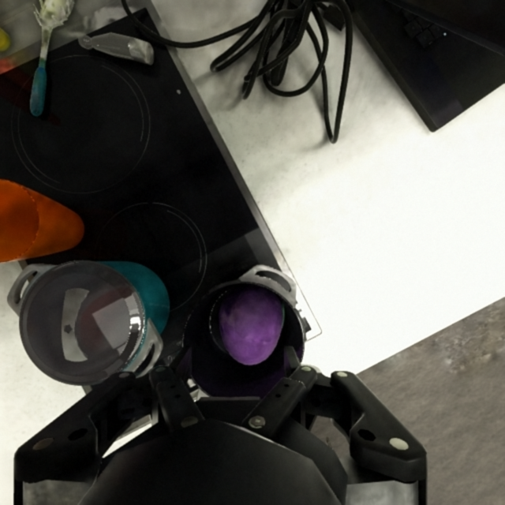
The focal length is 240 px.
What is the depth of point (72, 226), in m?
0.271
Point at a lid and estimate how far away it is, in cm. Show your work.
Pixel: (65, 322)
Endpoints: (18, 323), (144, 323)
Size in the image = 144 − 18 = 126 px
Actual size ≈ 11.3 cm
Distance from the camera = focal length × actual size ÷ size in the image = 240 × 11.3 ÷ 126 = 21.5 cm
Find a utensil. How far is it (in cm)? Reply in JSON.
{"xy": [53, 11], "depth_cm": 30.2}
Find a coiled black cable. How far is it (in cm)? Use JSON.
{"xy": [247, 92], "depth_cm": 25.7}
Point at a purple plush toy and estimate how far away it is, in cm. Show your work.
Pixel: (242, 316)
Endpoints: (218, 313), (279, 334)
Size in the image = √((279 − 218)² + (334 − 313)²) = 65 px
Actual size ≈ 6.8 cm
Distance from the camera = focal length × actual size ÷ size in the image = 240 × 6.8 ÷ 65 = 25.1 cm
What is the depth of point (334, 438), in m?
1.178
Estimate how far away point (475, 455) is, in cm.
118.1
